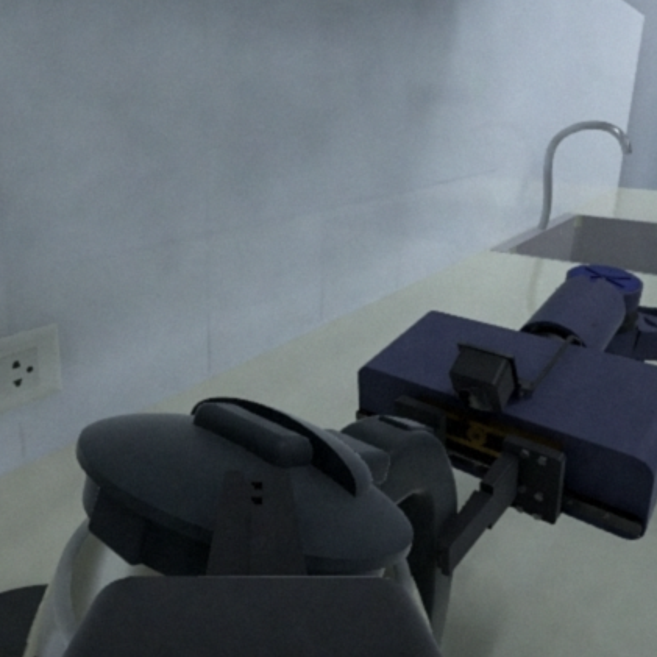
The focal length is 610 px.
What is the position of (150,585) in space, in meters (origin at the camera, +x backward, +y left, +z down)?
(-0.044, 0.013, 0.018)

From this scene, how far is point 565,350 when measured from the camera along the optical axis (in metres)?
0.366

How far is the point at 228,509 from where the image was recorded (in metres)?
0.110

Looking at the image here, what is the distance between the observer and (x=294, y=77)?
0.754 m

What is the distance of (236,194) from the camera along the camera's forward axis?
2.345ft

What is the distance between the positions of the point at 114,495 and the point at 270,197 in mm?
672

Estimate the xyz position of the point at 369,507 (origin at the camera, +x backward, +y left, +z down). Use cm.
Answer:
(-16.0, -0.9, 4.4)

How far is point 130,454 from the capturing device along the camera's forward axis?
0.471 ft

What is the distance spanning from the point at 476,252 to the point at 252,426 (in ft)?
4.474

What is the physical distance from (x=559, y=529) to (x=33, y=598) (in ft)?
1.309

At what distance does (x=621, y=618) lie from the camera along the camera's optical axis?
45.5 centimetres

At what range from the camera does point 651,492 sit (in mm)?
291

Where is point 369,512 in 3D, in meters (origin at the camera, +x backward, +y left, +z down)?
(-0.157, -0.009, 0.044)

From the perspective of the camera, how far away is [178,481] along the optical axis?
13.6 centimetres

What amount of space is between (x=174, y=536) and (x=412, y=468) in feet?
0.395

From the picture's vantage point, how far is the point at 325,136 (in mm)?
843
